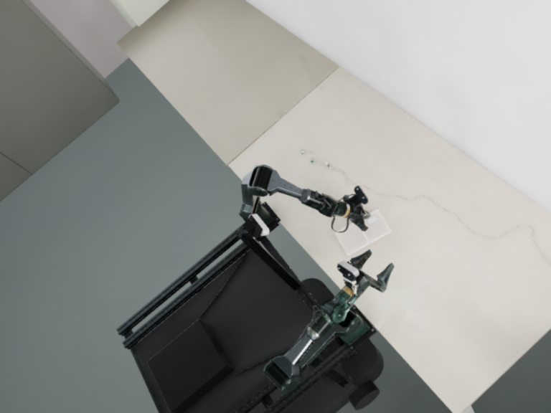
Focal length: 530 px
**What depth does the camera see the spot at pixel (262, 264) at? Tell me briefly.**
Looks like 213cm.

**What distance is the black box at (191, 371) from the camera at? Tell me briefly.**
Roughly 195cm.

**Checking: how far is the spot at pixel (261, 199) from my camera right now? Tell me briefly.**
Estimated at 227cm.

**From where this photo was taken, how far away is the spot at pixel (419, 342)? Tell me briefly.**
Maybe 175cm.

**How far off is the black box at (191, 371) from the spot at pixel (261, 199)? Tell me briefly.**
Looks like 76cm.

**How far from the camera would you say the spot at pixel (450, 226) is? Tell me briefly.**
189cm or so.

**Give the depth of the spot at pixel (419, 64) relative to the camera. Answer in a sentence.**
It's roughly 177cm from the lens.

**What's the camera's distance to the spot at pixel (358, 8)? Answer in a sentence.**
The camera is 185cm from the spot at pixel (358, 8).

